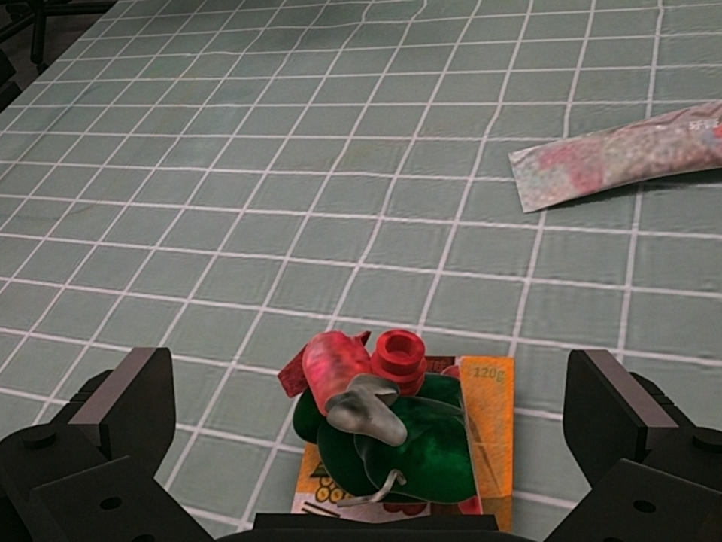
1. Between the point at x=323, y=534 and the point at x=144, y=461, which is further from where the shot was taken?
the point at x=144, y=461
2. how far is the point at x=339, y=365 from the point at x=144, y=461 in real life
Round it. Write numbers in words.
eleven centimetres
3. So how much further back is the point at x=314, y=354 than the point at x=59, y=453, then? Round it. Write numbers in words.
fifteen centimetres
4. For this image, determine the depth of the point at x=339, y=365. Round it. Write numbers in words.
twenty-three centimetres
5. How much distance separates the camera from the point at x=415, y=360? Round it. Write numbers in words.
twenty-two centimetres
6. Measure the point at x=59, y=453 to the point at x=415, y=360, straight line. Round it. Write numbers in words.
fourteen centimetres
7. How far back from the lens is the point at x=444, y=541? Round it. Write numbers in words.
eight centimetres
